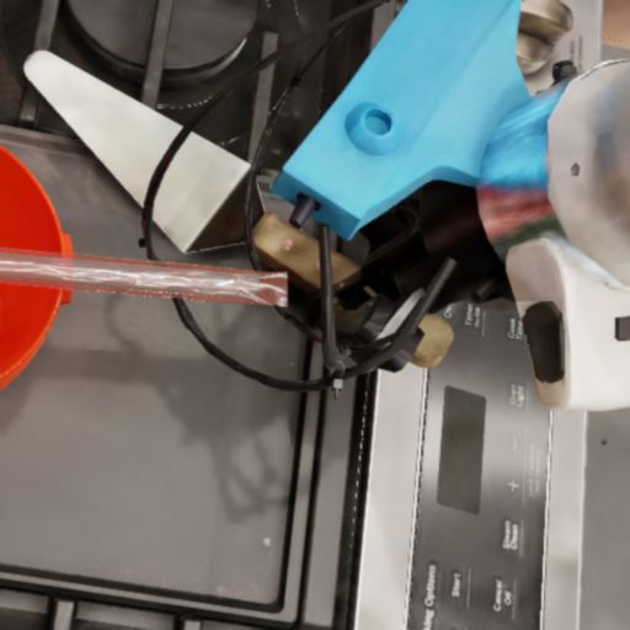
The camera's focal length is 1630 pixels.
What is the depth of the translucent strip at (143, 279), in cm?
69.9
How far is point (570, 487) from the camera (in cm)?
87.1
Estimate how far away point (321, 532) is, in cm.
77.3
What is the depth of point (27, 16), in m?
0.914
